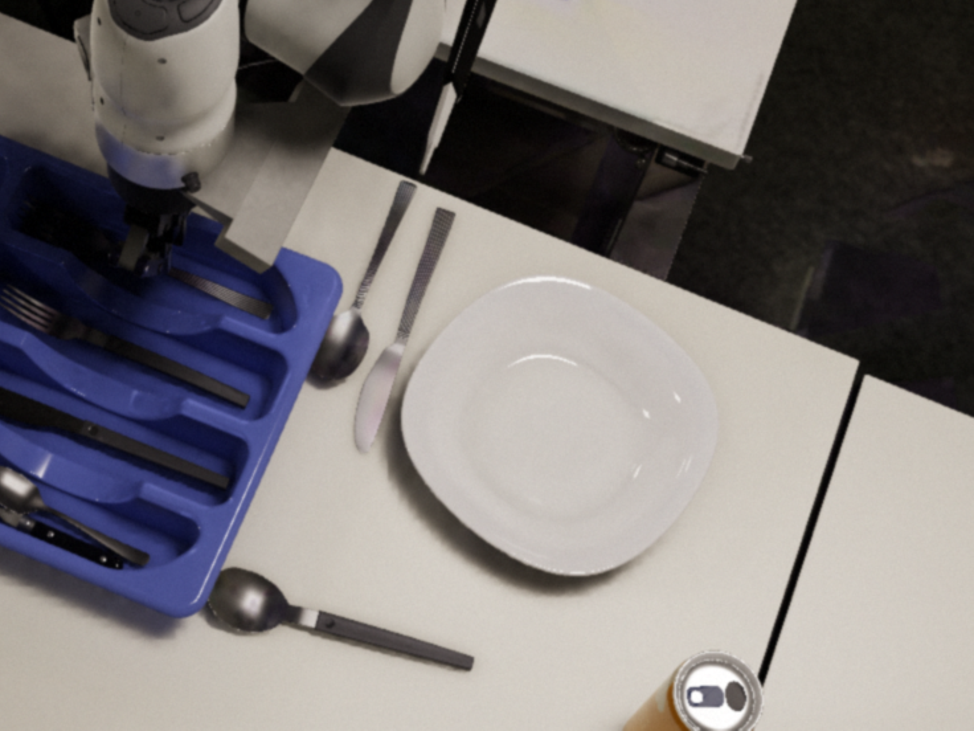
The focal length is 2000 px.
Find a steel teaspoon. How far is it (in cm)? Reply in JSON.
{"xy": [12, 493], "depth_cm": 140.5}
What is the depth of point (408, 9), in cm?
115.4
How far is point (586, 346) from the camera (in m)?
1.47
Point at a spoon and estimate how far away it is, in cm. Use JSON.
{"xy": [338, 341], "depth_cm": 147.6}
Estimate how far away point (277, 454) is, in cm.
143.6
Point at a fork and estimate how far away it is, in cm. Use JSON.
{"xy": [56, 326], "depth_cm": 146.5}
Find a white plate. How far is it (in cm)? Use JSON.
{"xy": [581, 448], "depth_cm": 144.7}
